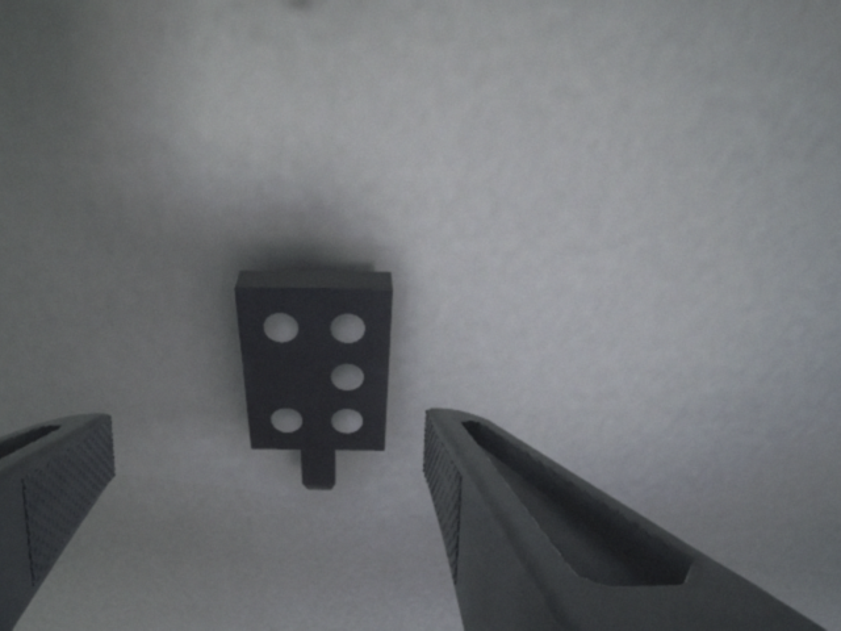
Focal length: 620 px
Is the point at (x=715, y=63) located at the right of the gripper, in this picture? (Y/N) Y
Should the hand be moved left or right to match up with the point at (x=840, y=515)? right
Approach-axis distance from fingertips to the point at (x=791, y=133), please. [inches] 1.2
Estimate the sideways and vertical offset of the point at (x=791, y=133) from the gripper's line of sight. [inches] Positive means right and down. (3.7, -1.9)
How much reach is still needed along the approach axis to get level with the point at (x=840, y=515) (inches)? 2.8
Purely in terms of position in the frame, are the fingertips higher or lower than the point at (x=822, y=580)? higher
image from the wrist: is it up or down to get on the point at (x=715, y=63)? up
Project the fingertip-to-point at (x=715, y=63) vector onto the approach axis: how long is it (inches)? 1.1
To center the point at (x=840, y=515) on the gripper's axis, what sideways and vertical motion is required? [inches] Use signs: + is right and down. (5.8, 2.0)
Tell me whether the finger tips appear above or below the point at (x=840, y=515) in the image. above
